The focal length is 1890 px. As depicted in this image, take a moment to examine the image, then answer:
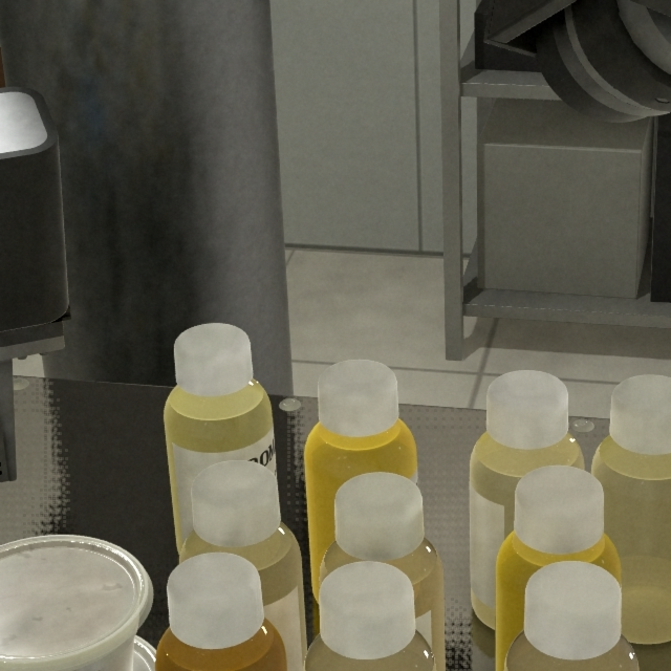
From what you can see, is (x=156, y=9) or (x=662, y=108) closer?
(x=662, y=108)

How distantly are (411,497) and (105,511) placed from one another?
0.217 m

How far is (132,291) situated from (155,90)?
0.126 m

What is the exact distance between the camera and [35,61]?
1.057 meters

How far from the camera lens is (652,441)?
2.201 ft

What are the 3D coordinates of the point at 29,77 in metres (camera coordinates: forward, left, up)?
(1.066, 0.172, 0.145)

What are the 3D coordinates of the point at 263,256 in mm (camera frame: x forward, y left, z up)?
(1138, 43, 48)

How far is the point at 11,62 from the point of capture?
1.078 metres

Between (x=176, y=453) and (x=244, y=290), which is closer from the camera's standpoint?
(x=176, y=453)

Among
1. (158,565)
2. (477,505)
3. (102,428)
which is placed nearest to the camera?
(477,505)

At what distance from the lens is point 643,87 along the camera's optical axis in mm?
713

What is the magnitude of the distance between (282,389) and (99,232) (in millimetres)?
174

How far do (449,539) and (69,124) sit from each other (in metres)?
0.403

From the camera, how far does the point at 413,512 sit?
62.2 centimetres

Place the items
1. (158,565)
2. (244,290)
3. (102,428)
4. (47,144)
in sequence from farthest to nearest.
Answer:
(244,290), (102,428), (158,565), (47,144)

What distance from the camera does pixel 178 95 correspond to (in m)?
1.053

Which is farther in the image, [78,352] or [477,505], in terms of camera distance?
[78,352]

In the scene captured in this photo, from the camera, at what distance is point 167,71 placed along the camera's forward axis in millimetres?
1044

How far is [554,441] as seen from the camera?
2.236 feet

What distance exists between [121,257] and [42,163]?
0.460m

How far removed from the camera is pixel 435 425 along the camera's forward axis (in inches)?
33.56

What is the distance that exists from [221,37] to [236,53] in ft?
0.054

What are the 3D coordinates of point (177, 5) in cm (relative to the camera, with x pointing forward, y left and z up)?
(103.0, 8.6, 17.9)
